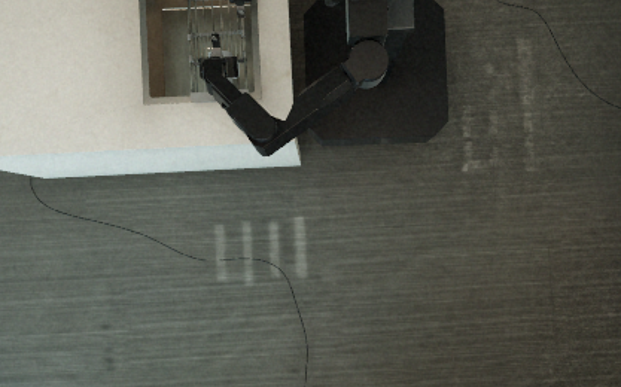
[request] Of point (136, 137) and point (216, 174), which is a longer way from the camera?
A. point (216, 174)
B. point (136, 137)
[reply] A.
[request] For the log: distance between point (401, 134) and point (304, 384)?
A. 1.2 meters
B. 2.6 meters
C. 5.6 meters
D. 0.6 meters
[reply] A.
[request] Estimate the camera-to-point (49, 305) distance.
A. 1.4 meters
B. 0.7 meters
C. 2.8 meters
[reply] C.
